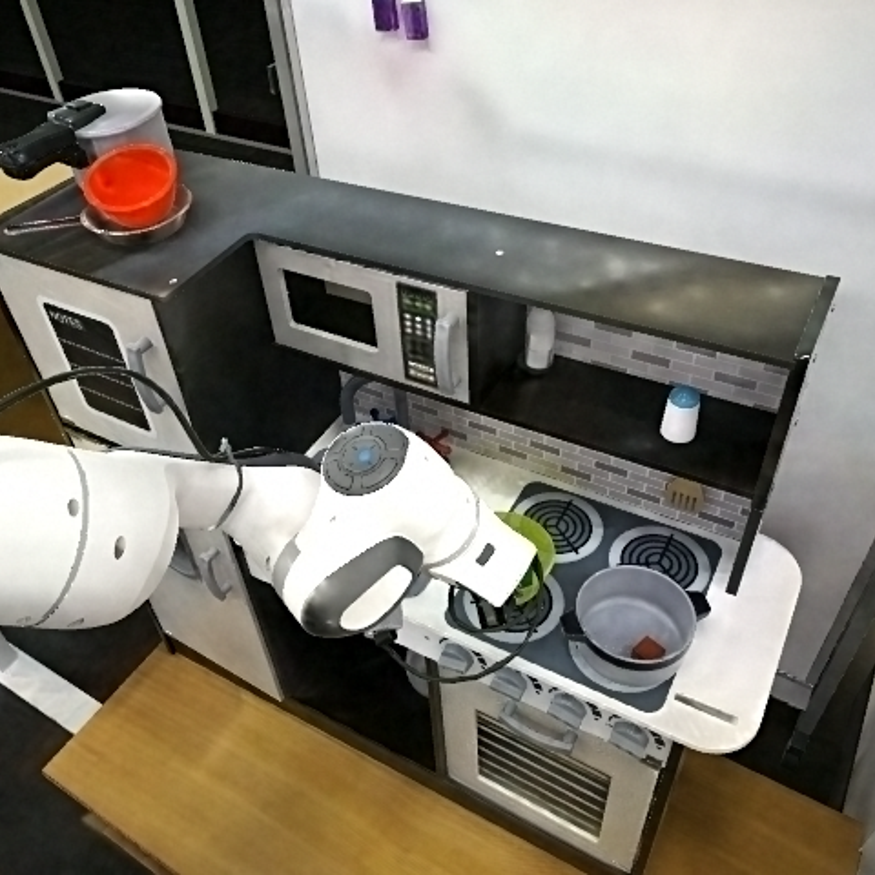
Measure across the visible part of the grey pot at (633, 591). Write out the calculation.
Actual span: about 12.4 cm
Edges: (578, 594), (686, 653)
Span in pixels = sqrt((686 - 578)^2 + (653 - 594)^2) = 123 px
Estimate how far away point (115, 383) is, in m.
1.012
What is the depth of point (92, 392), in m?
1.061
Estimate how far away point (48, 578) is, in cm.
45.4
